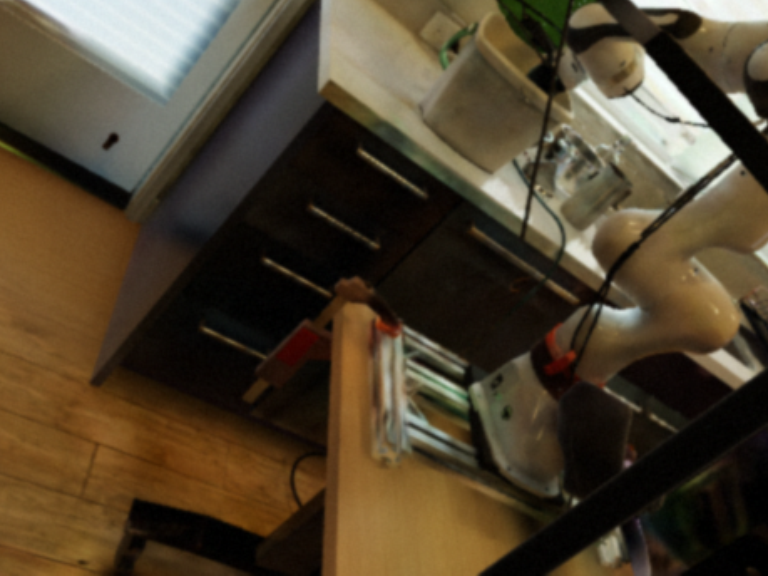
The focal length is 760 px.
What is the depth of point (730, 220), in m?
1.03
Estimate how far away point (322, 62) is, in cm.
141.2
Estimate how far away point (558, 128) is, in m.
2.16
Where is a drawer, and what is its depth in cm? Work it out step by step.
Pixel: (342, 241)
Edge pixels: (266, 192), (389, 270)
Apparent size = √((389 - 266)² + (270 - 192)²) = 146 px
True size ≈ 30.6 cm
Depth = focal length · true size / apparent size = 760 · 30.6 / 146 = 159.3 cm
